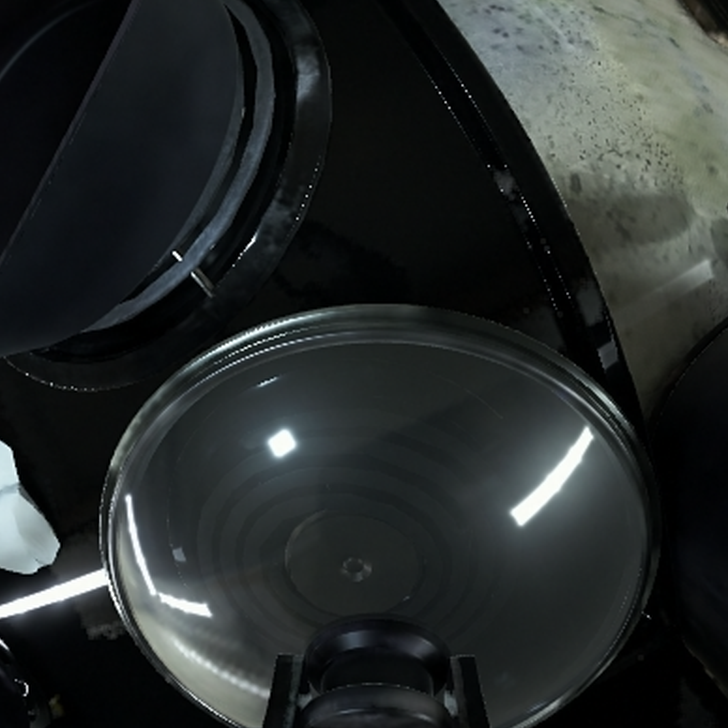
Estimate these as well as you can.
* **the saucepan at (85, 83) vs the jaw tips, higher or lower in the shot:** higher
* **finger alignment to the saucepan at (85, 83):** 5in to the left, 8in up
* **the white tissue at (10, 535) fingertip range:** 9in
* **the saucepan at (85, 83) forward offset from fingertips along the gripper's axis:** 3in
